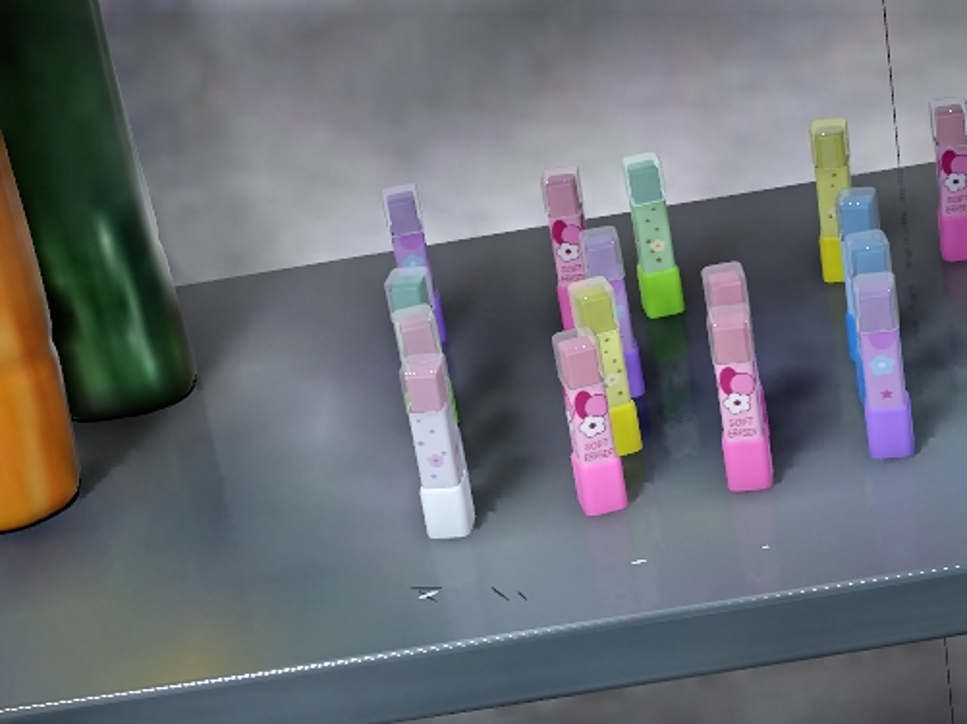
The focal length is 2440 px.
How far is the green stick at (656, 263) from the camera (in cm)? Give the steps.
Real span ≈ 5.5 cm
Endpoints: (646, 204), (665, 316)
Apparent span = √((665 - 646)² + (316 - 204)²) = 114 px
Depth = focal length × real span / apparent span = 2440 × 5.5 / 114 = 117.7 cm
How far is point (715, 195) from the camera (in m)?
1.268
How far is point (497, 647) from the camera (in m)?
0.907
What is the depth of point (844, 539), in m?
0.932
